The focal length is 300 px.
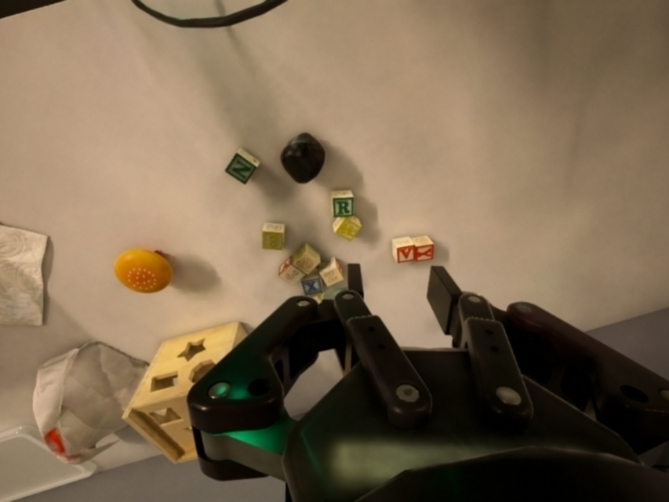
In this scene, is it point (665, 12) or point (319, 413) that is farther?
point (665, 12)

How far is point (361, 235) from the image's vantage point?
0.485 m

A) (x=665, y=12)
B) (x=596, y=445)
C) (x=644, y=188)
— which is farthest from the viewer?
(x=644, y=188)

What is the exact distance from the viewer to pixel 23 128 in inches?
14.81

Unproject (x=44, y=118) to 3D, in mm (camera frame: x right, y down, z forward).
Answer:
(-336, -155, 372)

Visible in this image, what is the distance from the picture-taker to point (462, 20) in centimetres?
35.1

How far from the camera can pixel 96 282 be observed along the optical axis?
0.486 metres

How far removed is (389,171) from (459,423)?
401mm

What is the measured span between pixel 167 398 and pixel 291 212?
31.8 cm

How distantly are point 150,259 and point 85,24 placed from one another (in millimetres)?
266

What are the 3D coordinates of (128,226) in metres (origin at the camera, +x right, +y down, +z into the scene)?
(-0.290, -0.035, 0.445)

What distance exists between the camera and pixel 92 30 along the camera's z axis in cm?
33.5

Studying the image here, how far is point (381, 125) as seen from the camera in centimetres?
40.4

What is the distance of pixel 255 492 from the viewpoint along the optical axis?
23.41 inches

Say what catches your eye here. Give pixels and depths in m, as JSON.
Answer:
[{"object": "crumpled paper towel", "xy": [0, 274], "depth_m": 0.461}, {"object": "white crumpled bag", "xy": [63, 410], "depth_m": 0.598}, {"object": "letter block", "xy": [285, 271], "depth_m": 0.470}]

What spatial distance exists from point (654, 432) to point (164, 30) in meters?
0.474

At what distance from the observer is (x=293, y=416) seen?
70.3 cm

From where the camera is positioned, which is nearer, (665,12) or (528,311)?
(528,311)
